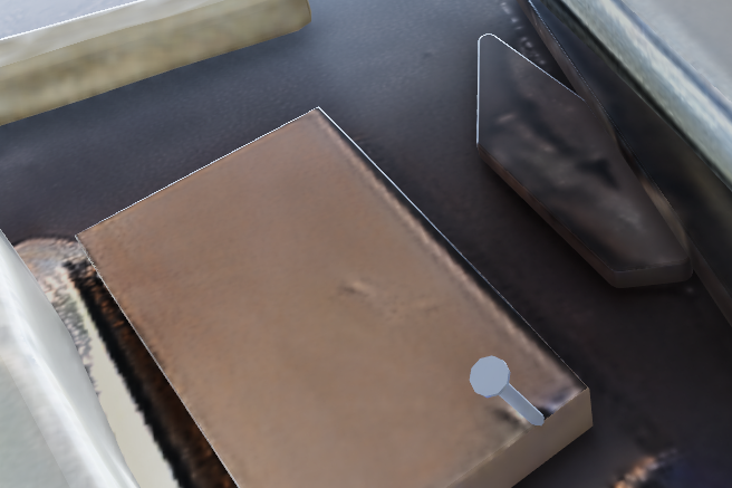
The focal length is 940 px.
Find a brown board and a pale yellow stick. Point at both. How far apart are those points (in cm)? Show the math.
Brown board: at (282, 247), depth ≈ 23.3 cm
Pale yellow stick: at (44, 79), depth ≈ 29.8 cm
Difference across the image ≈ 10.0 cm
Depth difference = 29.8 − 23.3 = 6.5 cm
Distance = √(difference across the image² + depth difference²) = √(10.0² + 6.5²) = 11.9 cm
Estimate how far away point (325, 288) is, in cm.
22.1
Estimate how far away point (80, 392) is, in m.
0.20
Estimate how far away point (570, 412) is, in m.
0.19
